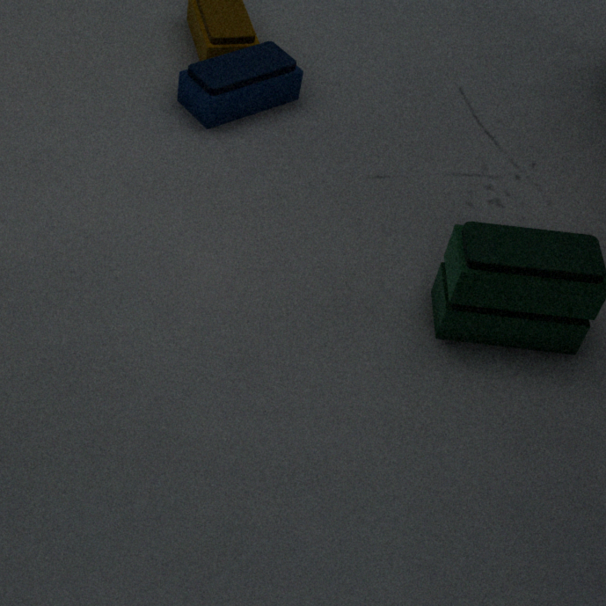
Query: Need depth of the blue brick @ (254, 80) from the camera.
A) 28.2 centimeters B) 56.5 centimeters
Result: B
Query: Measure longest side of the blue brick @ (254, 80).
A) 3.1 centimeters B) 6.8 centimeters C) 4.6 centimeters
Result: B
Query: Any idea how wide the blue brick @ (254, 80) is?
A) 3.7 centimeters B) 7.4 centimeters
Result: A
